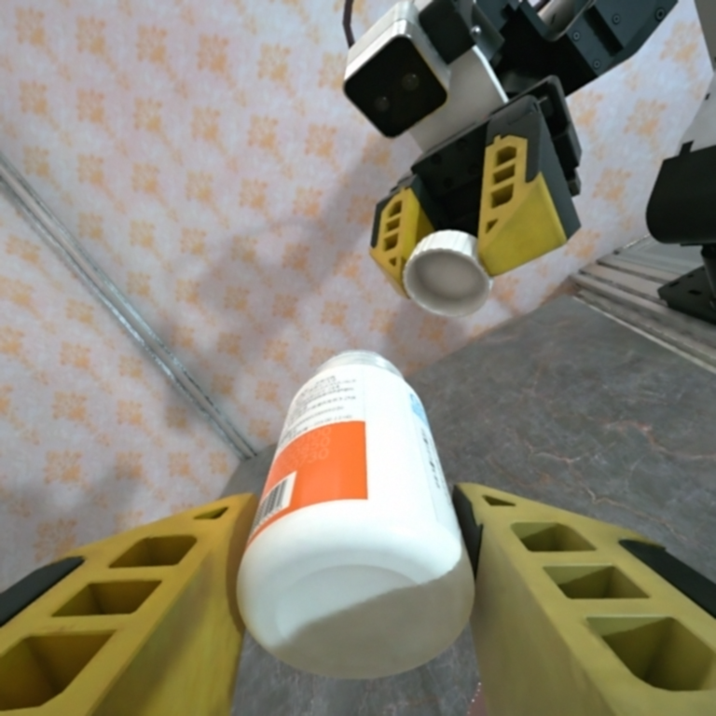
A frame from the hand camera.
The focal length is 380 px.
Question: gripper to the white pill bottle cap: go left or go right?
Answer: right

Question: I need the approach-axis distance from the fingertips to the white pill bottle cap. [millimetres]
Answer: 126

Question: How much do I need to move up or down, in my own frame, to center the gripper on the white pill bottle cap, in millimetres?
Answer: 31 up

